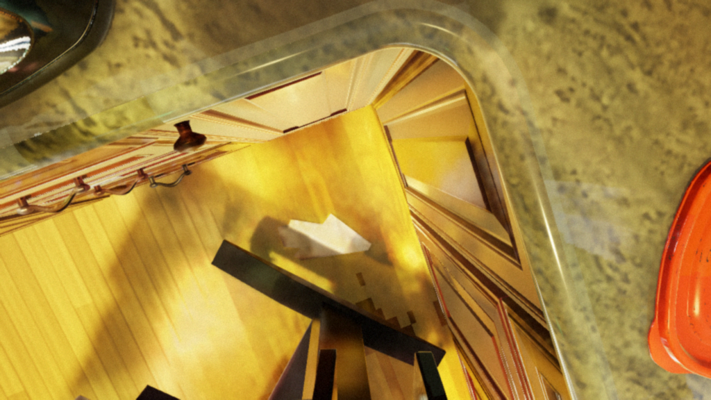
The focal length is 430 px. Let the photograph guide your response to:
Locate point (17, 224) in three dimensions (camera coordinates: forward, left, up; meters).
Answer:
(0.864, 0.681, -0.050)

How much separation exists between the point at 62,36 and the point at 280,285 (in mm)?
906

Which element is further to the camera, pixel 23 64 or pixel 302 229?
pixel 302 229

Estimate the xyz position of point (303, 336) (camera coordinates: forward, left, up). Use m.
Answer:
(1.115, 0.135, -0.355)

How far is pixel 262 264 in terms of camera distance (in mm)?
1068

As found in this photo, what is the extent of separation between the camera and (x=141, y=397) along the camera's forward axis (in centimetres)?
45.6

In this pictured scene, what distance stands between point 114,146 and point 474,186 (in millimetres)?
342

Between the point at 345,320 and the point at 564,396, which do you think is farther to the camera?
the point at 345,320

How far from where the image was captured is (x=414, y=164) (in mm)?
754

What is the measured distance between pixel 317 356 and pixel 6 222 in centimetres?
57.9

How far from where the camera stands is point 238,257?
107.4 cm

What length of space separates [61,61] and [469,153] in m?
0.327

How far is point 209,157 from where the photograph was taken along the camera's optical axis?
96.1cm

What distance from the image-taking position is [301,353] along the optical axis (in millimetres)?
1120

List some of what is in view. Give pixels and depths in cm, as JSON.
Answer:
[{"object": "paper", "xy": [297, 233], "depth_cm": 118.3}]

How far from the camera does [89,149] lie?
0.856 ft

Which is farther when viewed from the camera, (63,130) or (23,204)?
(23,204)

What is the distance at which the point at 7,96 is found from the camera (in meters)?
0.226
